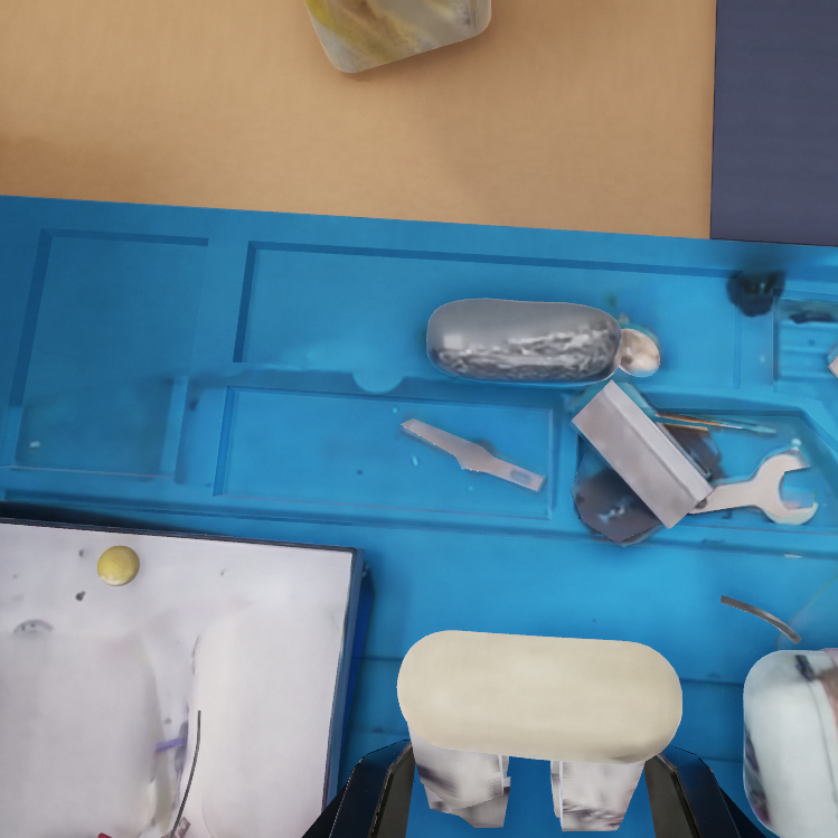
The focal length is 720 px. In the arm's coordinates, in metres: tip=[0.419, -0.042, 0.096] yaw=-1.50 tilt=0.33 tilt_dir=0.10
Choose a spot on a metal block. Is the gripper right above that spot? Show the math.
Metal block: pixel (634, 453)
Going straight down, the gripper lands at: (528, 733)
Offset right in the image ≈ 0.028 m
Offset up in the image ≈ 0.072 m
Image right, in the arm's axes = (cos(yaw), sin(yaw)) = (cos(-1.50), sin(-1.50)) = (0.071, -0.997)
Image up, in the arm's axes = (-sin(yaw), cos(yaw)) = (0.997, 0.071)
Move = offset right × image right + offset up × image up = 0.028 × (0.071, -0.997) + 0.072 × (0.997, 0.071) = (0.074, -0.023) m
Target = tip + move = (0.419, -0.042) + (0.074, -0.023) = (0.493, -0.065) m
Distance to move = √(0.074² + (-0.023)²) = 0.077 m
Lined up (within 0.02 m)? 0.077 ≥ 0.02, so no
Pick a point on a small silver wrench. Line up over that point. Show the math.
Small silver wrench: pixel (764, 490)
Going straight down, the gripper lands at: (528, 733)
Offset right in the image ≈ 0.064 m
Offset up in the image ≈ 0.063 m
Image right, in the arm's axes = (cos(yaw), sin(yaw)) = (cos(-1.50), sin(-1.50)) = (0.071, -0.997)
Image up, in the arm's axes = (-sin(yaw), cos(yaw)) = (0.997, 0.071)
Move = offset right × image right + offset up × image up = 0.064 × (0.071, -0.997) + 0.063 × (0.997, 0.071) = (0.067, -0.059) m
Target = tip + move = (0.419, -0.042) + (0.067, -0.059) = (0.486, -0.101) m
Distance to move = √(0.067² + (-0.059)²) = 0.089 m
Lined up before moving (within 0.02 m)? 0.089 ≥ 0.02, so no
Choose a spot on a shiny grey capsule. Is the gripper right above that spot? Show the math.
Shiny grey capsule: pixel (557, 352)
Going straight down, the gripper lands at: (528, 733)
Offset right in the image ≈ 0.008 m
Offset up in the image ≈ 0.098 m
Image right, in the arm's axes = (cos(yaw), sin(yaw)) = (cos(-1.50), sin(-1.50)) = (0.071, -0.997)
Image up, in the arm's axes = (-sin(yaw), cos(yaw)) = (0.997, 0.071)
Move = offset right × image right + offset up × image up = 0.008 × (0.071, -0.997) + 0.098 × (0.997, 0.071) = (0.098, -0.001) m
Target = tip + move = (0.419, -0.042) + (0.098, -0.001) = (0.517, -0.043) m
Distance to move = √(0.098² + (-0.001)²) = 0.098 m
Lined up (within 0.02 m)? 0.098 ≥ 0.02, so no
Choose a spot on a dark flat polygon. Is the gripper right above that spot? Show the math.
Dark flat polygon: pixel (622, 511)
Going straight down, the gripper lands at: (528, 733)
Offset right in the image ≈ 0.025 m
Offset up in the image ≈ 0.057 m
Image right, in the arm's axes = (cos(yaw), sin(yaw)) = (cos(-1.50), sin(-1.50)) = (0.071, -0.997)
Image up, in the arm's axes = (-sin(yaw), cos(yaw)) = (0.997, 0.071)
Move = offset right × image right + offset up × image up = 0.025 × (0.071, -0.997) + 0.057 × (0.997, 0.071) = (0.059, -0.021) m
Target = tip + move = (0.419, -0.042) + (0.059, -0.021) = (0.478, -0.063) m
Distance to move = √(0.059² + (-0.021)²) = 0.063 m
Lined up (within 0.02 m)? 0.063 ≥ 0.02, so no
